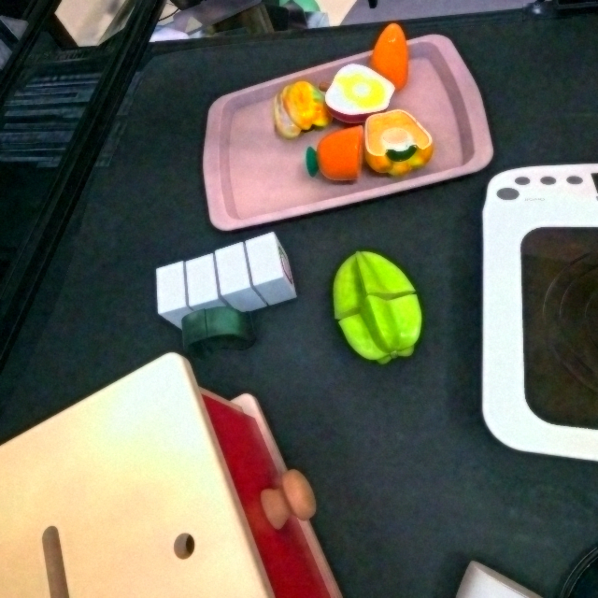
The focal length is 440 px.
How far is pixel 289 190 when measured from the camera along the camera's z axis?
1.157ft

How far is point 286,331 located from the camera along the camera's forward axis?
30.7cm

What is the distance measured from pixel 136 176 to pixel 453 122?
279mm

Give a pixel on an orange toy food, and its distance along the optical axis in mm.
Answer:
(383,137), 323 mm

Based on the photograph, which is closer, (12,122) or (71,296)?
(71,296)

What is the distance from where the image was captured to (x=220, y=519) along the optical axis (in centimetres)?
16.3

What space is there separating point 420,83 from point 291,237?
0.171 metres

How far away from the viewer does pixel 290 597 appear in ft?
0.585

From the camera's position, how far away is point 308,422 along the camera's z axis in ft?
0.913

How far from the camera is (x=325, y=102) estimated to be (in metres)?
0.345

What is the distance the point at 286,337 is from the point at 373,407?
7.6 cm

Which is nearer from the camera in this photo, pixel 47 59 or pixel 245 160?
pixel 245 160

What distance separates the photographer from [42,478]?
0.187 meters

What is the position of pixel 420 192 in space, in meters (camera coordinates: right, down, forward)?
(0.090, -0.079, 0.325)

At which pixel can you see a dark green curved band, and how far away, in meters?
(215,331), 0.280 meters

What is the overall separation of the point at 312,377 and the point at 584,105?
0.280m

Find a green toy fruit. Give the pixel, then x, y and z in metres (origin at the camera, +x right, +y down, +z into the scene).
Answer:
(379,317), at (0.045, 0.010, 0.246)

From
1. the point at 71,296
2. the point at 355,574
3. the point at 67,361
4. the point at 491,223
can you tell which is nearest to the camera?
the point at 355,574

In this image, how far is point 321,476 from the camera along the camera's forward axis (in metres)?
0.264

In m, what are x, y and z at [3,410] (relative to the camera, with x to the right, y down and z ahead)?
(-0.230, 0.087, 0.341)
